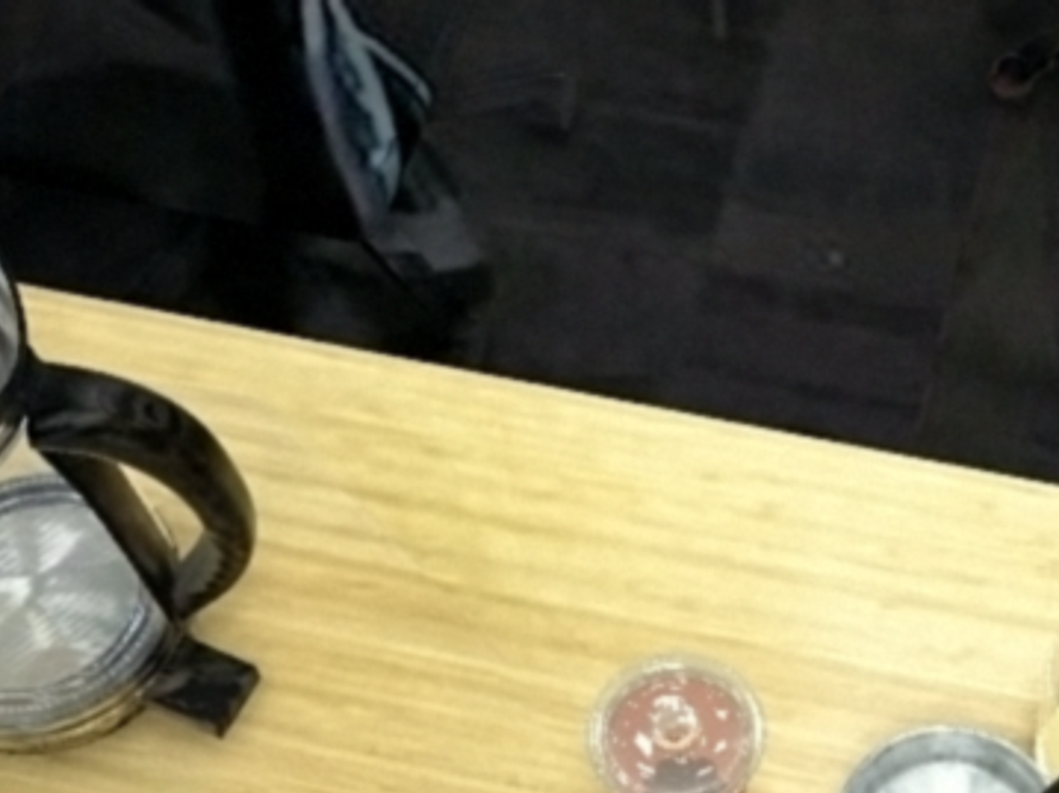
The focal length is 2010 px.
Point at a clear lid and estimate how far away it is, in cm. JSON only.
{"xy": [650, 756], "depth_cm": 100.0}
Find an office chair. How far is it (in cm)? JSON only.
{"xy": [331, 113], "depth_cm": 191.5}
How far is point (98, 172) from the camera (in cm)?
189.4
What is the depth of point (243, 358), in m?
1.217
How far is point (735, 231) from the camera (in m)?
2.204
